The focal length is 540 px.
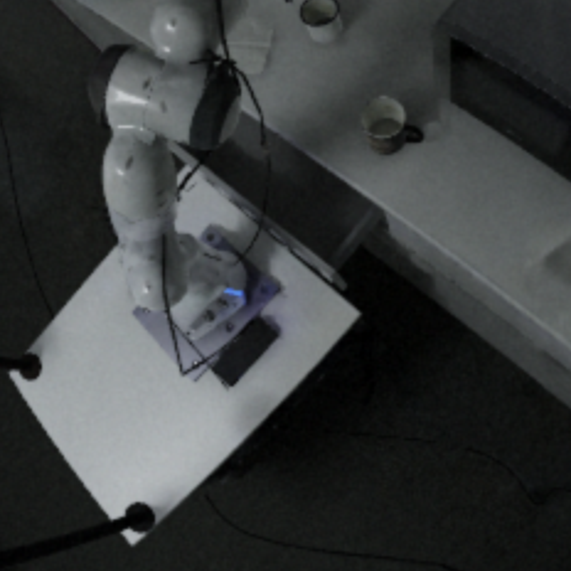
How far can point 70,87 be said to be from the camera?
8.335ft

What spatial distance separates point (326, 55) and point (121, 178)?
702 mm

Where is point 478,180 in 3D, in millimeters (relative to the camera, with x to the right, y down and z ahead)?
(389, -198, 1021)

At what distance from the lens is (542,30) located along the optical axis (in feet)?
2.546

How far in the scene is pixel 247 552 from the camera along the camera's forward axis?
6.137ft

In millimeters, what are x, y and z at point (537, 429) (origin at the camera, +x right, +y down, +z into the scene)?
(865, 519, 1696)

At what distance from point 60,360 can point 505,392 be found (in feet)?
4.663

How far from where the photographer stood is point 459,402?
5.870 ft

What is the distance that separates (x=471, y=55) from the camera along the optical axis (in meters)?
0.831

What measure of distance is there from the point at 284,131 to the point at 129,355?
0.671 metres

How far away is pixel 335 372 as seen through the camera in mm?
1922

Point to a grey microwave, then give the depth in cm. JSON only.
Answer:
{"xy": [537, 57], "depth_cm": 77.3}

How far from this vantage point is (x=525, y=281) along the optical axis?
37.94 inches

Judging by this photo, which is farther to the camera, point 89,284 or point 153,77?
point 89,284

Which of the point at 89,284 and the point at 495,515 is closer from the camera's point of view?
the point at 89,284

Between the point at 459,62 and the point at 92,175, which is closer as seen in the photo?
the point at 459,62

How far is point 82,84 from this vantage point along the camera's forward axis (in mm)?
2519

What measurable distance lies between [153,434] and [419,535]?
1.050 meters
